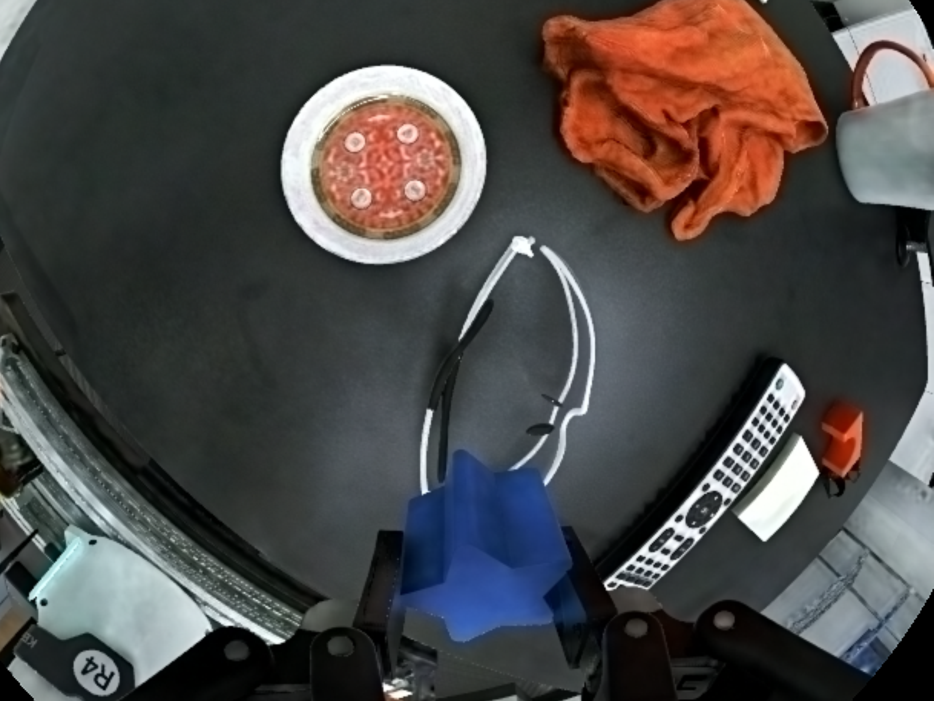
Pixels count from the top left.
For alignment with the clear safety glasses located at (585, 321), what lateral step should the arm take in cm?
right by 5.6
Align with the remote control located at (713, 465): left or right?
right
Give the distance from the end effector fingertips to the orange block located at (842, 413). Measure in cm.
33.2
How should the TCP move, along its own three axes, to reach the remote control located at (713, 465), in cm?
right by 15.1, down by 2.6 and forward by 8.1
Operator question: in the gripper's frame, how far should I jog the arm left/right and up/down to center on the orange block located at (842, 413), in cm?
right by 31.8 and down by 1.9
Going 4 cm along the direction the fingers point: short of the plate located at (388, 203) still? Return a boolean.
True
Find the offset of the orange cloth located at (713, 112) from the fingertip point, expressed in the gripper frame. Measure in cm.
right by 12.5, up by 16.5 and forward by 5.6
